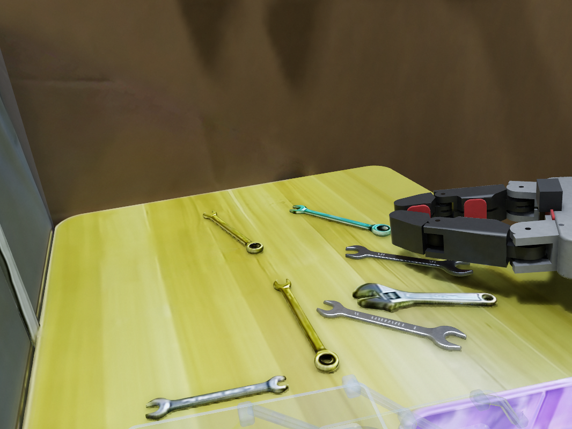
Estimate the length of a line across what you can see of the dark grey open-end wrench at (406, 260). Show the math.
Actual size ≈ 14.4 cm
Endpoints: (358, 252), (473, 271)
Size in the image = √((473 − 358)² + (271 − 252)²) = 117 px
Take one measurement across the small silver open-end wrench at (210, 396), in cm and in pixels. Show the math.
Actual size ≈ 10.1 cm
Endpoints: (159, 408), (276, 383)
Size in the image = √((276 − 159)² + (408 − 383)²) = 120 px
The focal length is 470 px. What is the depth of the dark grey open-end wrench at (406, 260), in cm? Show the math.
Depth = focal length × actual size / size in the image = 470 × 14.4 / 117 = 57.8 cm
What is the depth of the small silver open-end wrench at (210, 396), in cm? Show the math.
Depth = focal length × actual size / size in the image = 470 × 10.1 / 120 = 39.6 cm
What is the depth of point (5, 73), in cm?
64.7
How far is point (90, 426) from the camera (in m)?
0.386
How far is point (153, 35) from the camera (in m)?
0.718
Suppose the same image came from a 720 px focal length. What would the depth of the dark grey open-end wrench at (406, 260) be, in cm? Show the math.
Depth = focal length × actual size / size in the image = 720 × 14.4 / 117 = 88.6 cm
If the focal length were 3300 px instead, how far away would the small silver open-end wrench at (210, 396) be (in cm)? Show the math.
Depth = focal length × actual size / size in the image = 3300 × 10.1 / 120 = 277.8 cm
